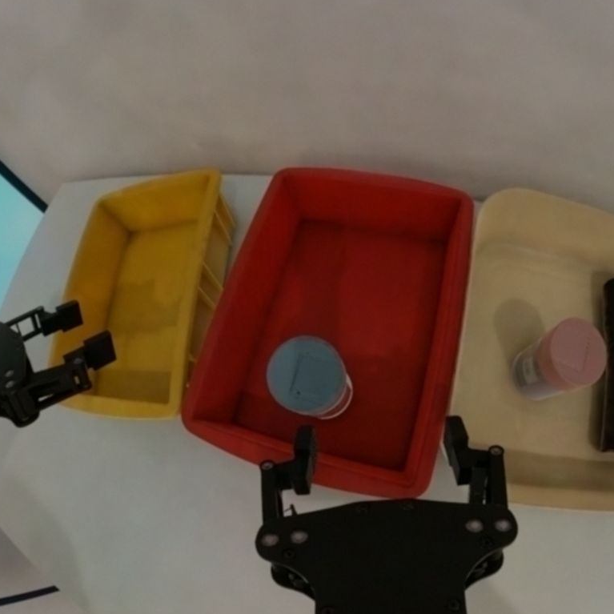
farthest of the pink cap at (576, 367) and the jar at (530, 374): The jar
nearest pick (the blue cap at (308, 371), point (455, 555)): Point (455, 555)
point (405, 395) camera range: 27.1 cm
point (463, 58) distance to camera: 19.1 cm
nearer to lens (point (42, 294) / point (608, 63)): Point (608, 63)
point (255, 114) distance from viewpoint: 31.3 cm
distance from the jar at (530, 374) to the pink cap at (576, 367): 4.5 cm
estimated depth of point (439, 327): 25.4 cm
